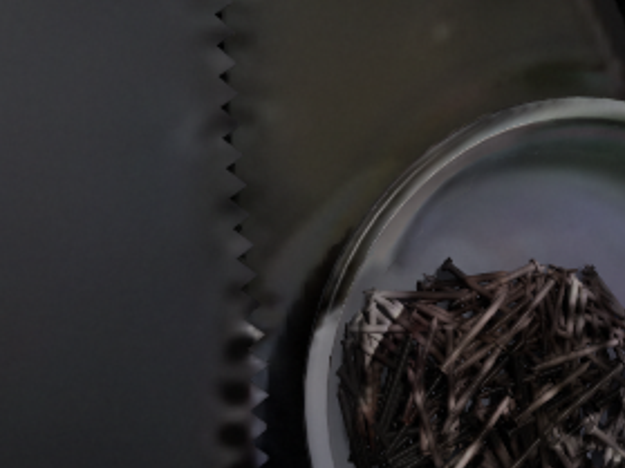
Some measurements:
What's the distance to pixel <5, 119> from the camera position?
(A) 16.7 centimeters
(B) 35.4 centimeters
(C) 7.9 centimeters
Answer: A
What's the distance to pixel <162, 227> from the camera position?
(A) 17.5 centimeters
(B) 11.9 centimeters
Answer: A
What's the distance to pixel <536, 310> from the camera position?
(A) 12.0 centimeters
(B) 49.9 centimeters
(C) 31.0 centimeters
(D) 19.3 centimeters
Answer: D
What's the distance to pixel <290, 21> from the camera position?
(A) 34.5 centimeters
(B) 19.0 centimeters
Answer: B
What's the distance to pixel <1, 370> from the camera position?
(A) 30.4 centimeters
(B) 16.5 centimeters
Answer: B
